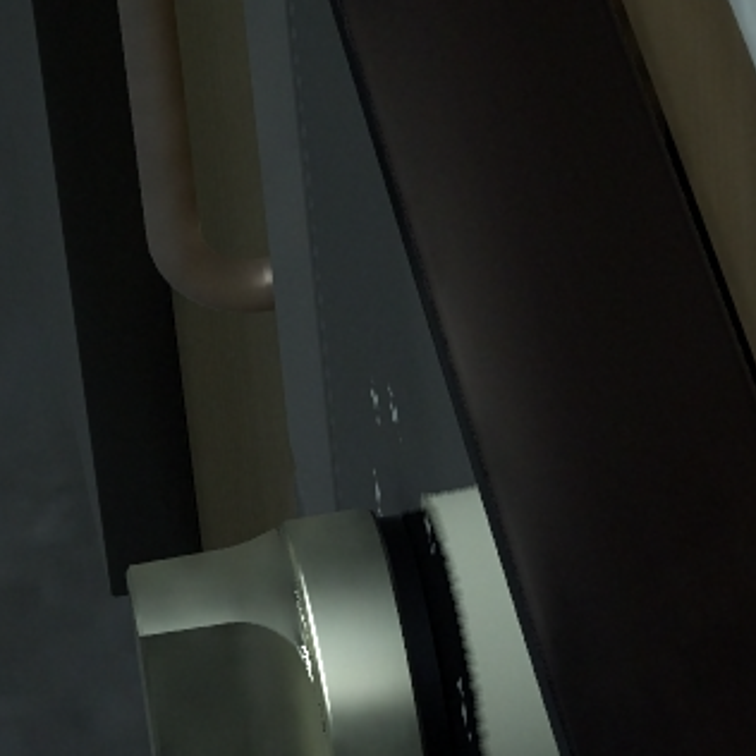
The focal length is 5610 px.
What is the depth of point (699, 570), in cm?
48.2
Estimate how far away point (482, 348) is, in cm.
50.7
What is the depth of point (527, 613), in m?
0.479
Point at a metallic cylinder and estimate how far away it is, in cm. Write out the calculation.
Location: (285, 656)
Edges: (148, 730), (442, 685)
Span in the image = √((442 − 148)² + (730 − 685)²) = 297 px
True span ≈ 3.0 cm
Depth = focal length × true span / span in the image = 5610 × 3.0 / 297 = 56.7 cm
